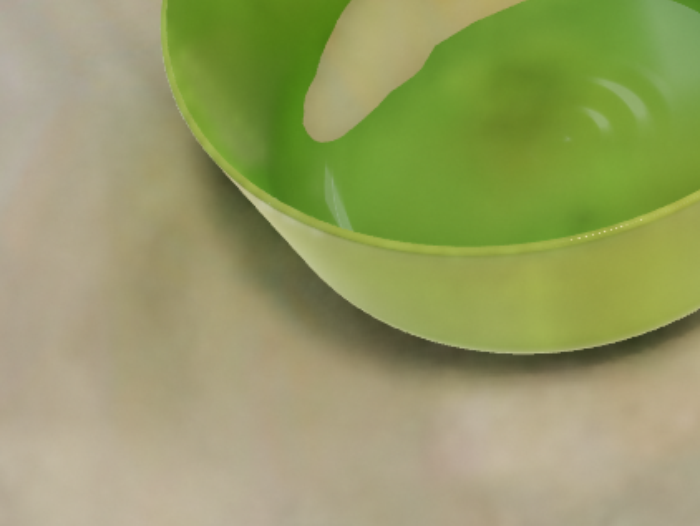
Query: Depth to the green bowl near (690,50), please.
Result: About 43.2 cm.
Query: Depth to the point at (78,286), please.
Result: About 40.5 cm.
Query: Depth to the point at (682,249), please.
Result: About 36.4 cm.
